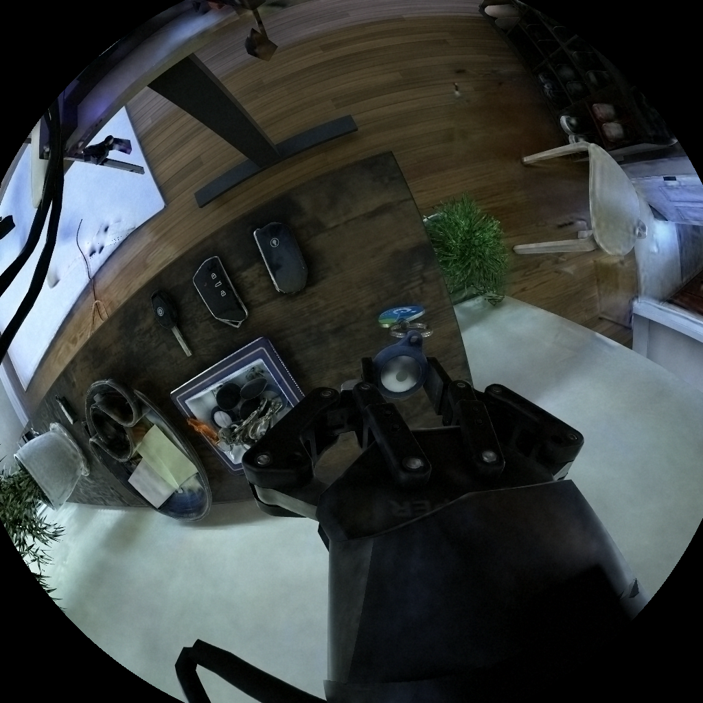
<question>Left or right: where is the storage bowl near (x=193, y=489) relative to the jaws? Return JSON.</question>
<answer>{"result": "left"}</answer>
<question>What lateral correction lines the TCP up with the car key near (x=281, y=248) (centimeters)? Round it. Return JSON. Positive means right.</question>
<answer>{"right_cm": -9}</answer>
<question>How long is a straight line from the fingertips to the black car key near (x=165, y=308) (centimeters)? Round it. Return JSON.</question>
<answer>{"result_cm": 26}</answer>
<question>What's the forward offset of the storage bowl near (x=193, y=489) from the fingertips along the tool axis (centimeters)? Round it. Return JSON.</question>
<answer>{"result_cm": 9}</answer>
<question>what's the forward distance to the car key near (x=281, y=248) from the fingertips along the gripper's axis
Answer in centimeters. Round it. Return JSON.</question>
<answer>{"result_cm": 9}</answer>
